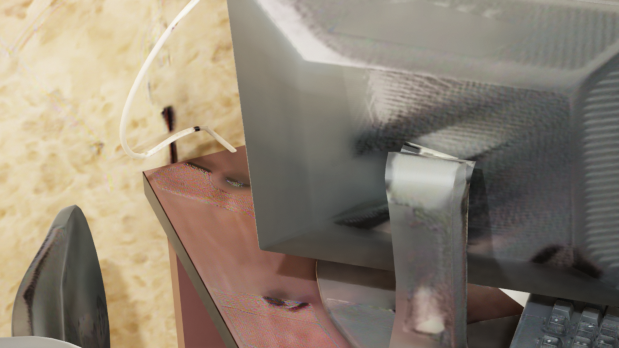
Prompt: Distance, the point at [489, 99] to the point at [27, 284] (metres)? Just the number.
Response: 0.47

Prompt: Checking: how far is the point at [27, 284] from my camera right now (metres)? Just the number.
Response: 2.01

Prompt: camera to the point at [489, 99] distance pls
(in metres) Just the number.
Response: 1.81

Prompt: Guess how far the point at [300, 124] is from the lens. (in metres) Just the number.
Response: 1.89

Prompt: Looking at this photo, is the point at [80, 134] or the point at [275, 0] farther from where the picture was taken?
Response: point at [80, 134]

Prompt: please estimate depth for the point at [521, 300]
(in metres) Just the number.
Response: 2.05

